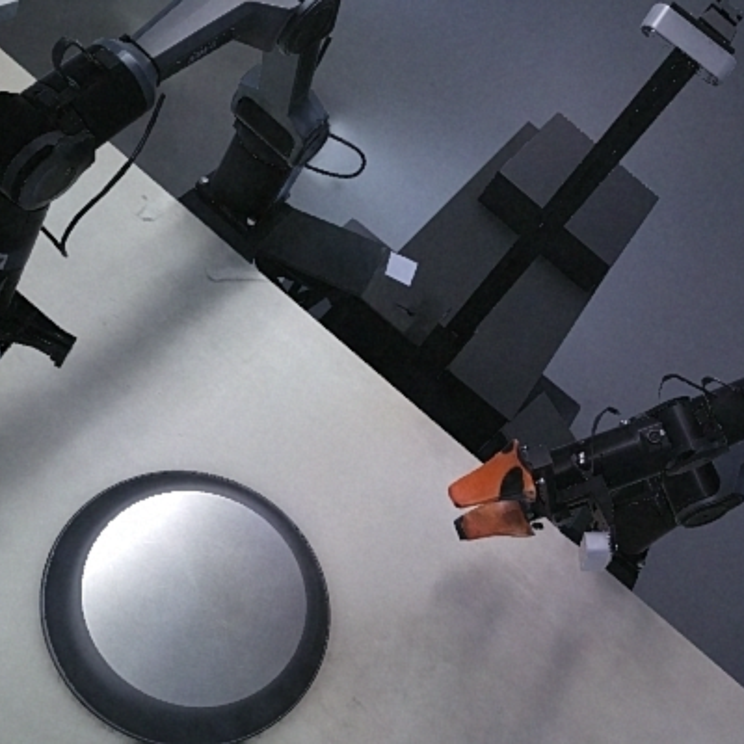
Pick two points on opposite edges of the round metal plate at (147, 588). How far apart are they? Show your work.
Actual span ≈ 25.3 cm
Opposite edges: (39, 607), (329, 607)
Span in the image = 329 - 39 = 290 px
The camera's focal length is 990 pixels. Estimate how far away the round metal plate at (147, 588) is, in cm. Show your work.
Depth = focal length · actual span / span in the image = 990 · 25.3 / 290 = 86.4 cm
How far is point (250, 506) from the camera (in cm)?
95.1
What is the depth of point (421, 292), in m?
1.390
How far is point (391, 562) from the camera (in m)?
1.016
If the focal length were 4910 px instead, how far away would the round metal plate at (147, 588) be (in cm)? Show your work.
Depth = focal length · actual span / span in the image = 4910 · 25.3 / 290 = 428.4 cm
